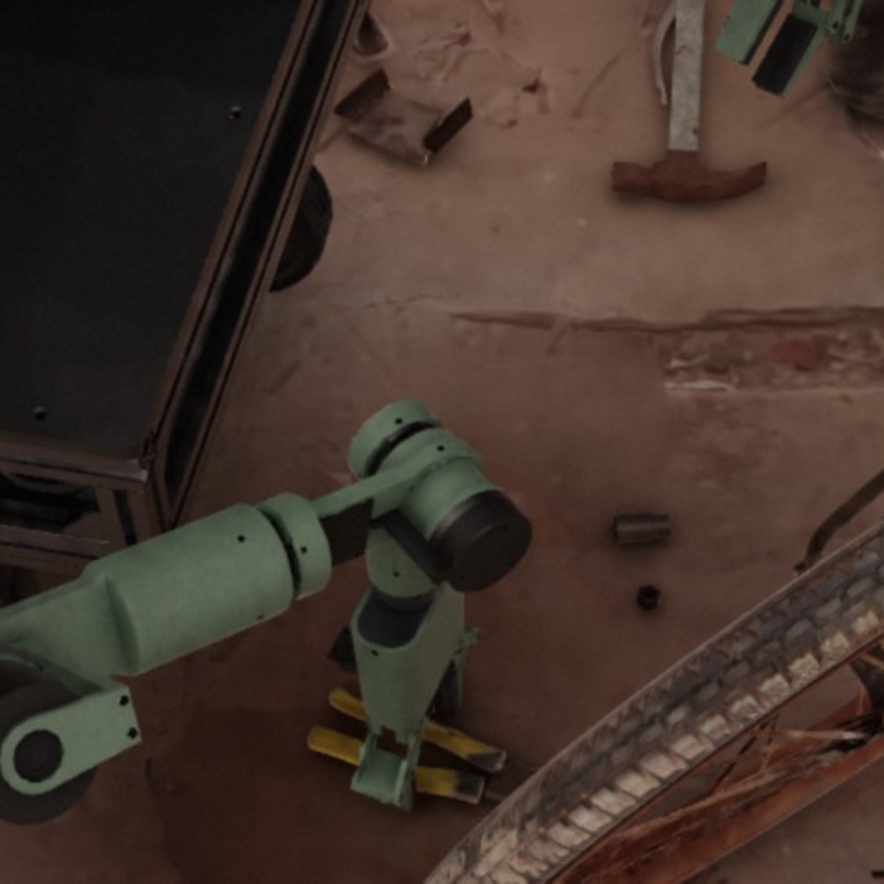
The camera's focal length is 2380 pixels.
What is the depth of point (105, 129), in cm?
145.9
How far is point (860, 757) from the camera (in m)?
1.54
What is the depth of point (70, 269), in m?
1.39
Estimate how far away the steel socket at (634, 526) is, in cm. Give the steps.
True size ≈ 3.9 cm
Endpoints: (615, 528), (669, 524)
Size in the image = √((669 − 615)² + (528 − 524)²) = 54 px
Distance from the camera = focal length × true size / size in the image = 2380 × 3.9 / 54 = 171.9 cm
